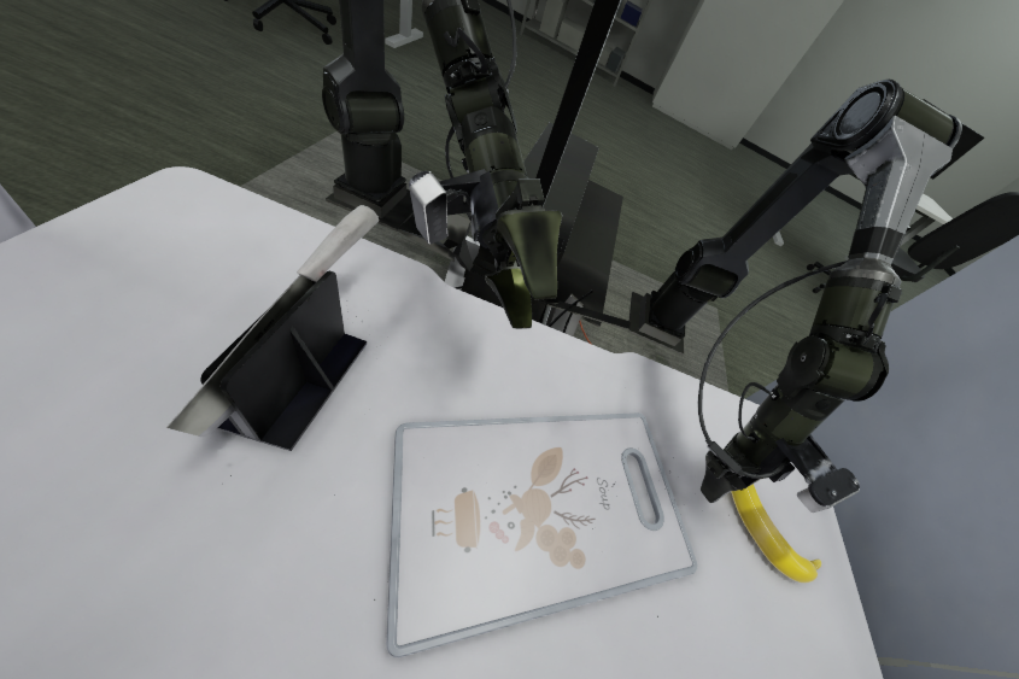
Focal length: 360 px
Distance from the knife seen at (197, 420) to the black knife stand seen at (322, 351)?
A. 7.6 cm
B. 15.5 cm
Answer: B.
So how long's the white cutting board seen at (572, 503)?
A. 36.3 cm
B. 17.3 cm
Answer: A.
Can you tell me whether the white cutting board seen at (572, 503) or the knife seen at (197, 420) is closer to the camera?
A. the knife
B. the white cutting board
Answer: A.
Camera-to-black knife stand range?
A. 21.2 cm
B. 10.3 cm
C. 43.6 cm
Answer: C.
